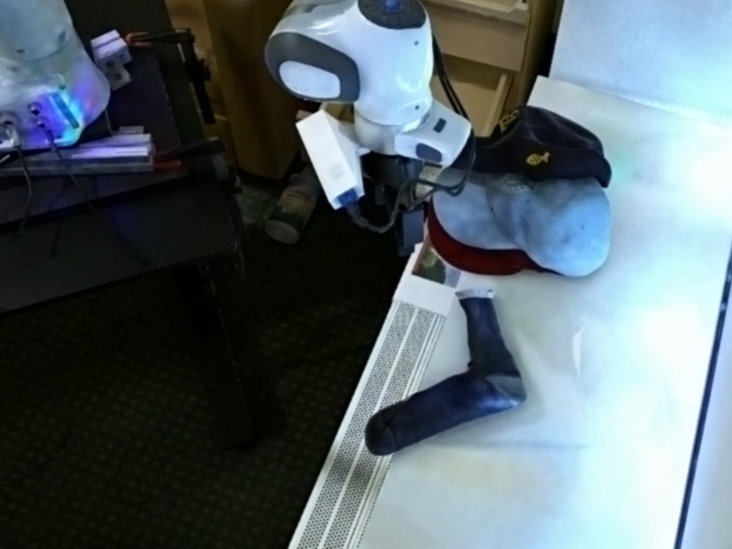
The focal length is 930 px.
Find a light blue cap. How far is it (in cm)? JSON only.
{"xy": [576, 212], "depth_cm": 123.7}
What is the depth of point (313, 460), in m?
1.920
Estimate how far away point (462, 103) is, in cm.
199.4
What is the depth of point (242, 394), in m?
1.911
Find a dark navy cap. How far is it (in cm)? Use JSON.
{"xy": [544, 141], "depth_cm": 130.3}
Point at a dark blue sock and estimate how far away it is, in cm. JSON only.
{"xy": [395, 432], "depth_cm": 112.7}
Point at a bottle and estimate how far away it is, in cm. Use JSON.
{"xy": [303, 187], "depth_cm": 221.7}
